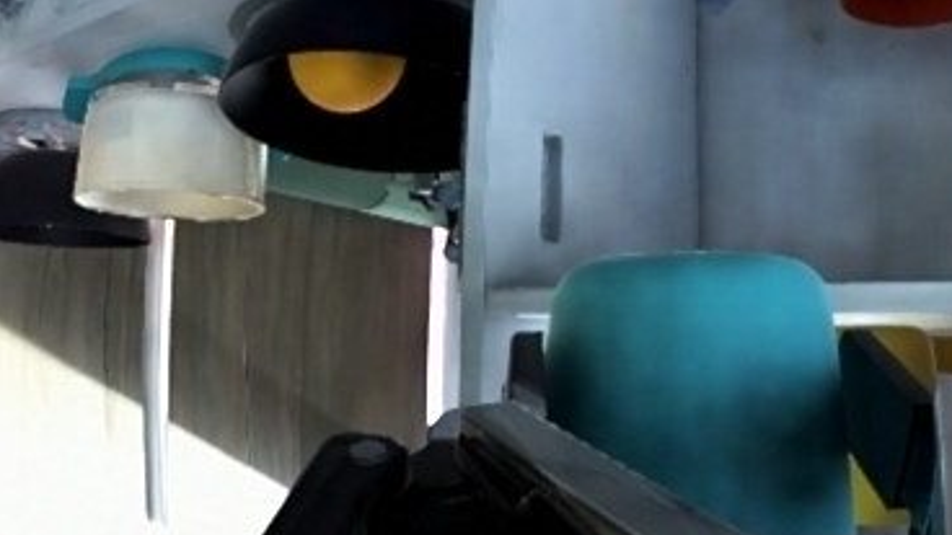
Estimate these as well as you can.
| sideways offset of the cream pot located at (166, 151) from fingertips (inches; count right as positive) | -9.4 |
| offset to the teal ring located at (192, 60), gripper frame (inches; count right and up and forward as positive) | (-9.1, 1.9, 11.9) |
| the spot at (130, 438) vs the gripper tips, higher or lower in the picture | lower |
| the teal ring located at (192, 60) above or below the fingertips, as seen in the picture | above |
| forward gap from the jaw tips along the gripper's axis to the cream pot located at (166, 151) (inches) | 10.7 |
